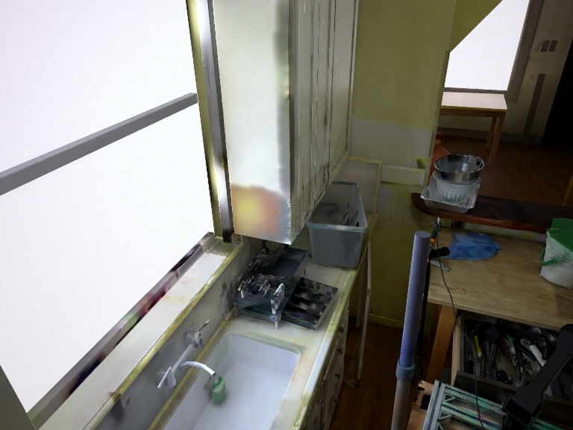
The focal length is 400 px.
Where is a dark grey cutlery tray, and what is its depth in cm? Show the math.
Pixel: (312, 306)
Opposite edges: (293, 294), (326, 312)
Size in the image = √((326 - 293)² + (312 - 294)²) = 38 px
Real size ≈ 16.2 cm
Depth = focal length · real size / size in the image = 400 · 16.2 / 38 = 170.5 cm
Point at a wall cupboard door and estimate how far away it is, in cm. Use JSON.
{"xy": [307, 113], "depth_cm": 147.3}
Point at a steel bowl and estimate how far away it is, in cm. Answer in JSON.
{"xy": [448, 170], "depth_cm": 222.3}
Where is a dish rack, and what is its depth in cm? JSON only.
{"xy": [264, 288], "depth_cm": 170.1}
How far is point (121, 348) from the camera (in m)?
1.228
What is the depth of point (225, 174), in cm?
154.3
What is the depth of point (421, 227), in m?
2.394
